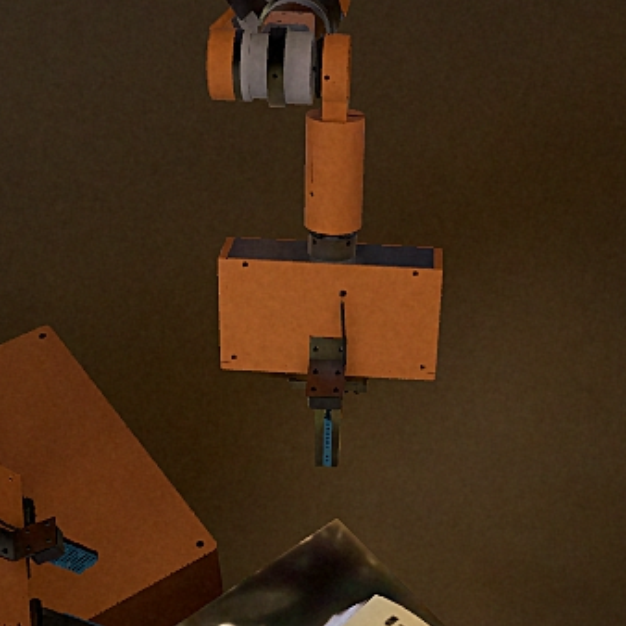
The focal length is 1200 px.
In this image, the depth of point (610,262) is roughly 2.53 m.
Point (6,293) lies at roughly 2.50 m from the camera.
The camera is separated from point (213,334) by 2.40 m.
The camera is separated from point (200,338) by 2.39 m.
